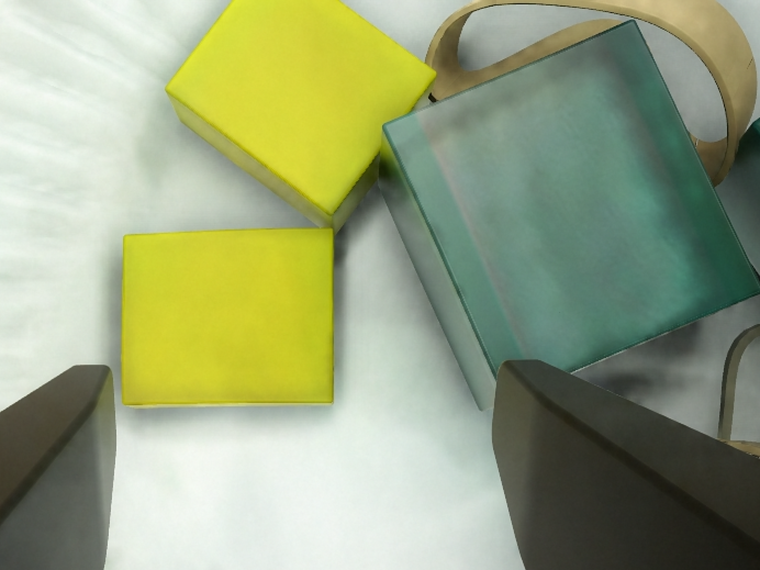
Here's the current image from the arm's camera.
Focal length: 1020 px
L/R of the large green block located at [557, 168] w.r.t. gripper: right
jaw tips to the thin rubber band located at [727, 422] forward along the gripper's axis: 0.034 m
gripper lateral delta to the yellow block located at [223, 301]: 0.009 m left
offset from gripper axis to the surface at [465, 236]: 0.023 m right / 0.010 m up
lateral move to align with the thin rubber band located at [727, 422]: 0.066 m right
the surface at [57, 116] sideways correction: 0.035 m left
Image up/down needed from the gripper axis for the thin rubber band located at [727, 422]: down
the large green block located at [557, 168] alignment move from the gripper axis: 0.035 m right / 0.019 m up
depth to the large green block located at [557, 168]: 0.134 m
